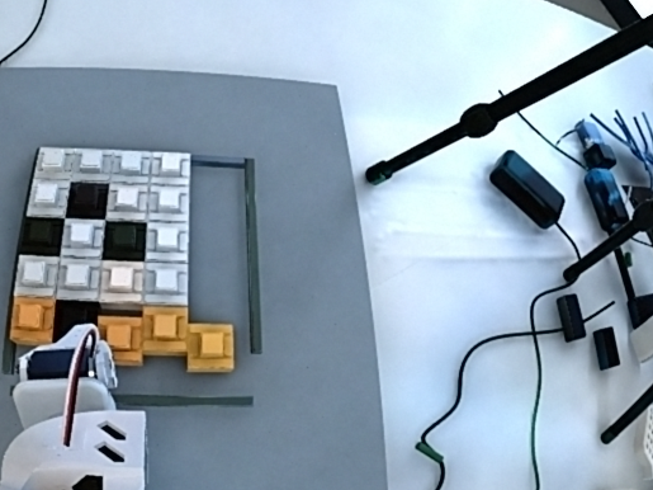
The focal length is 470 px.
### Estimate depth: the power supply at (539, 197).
470 mm

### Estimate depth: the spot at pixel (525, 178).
473 mm

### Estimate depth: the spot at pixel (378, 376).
369 mm

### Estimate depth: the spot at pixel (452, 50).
576 mm

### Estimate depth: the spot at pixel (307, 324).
368 mm

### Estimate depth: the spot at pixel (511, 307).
442 mm

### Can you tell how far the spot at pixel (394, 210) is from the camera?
441 mm

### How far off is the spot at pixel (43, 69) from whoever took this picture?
379 mm

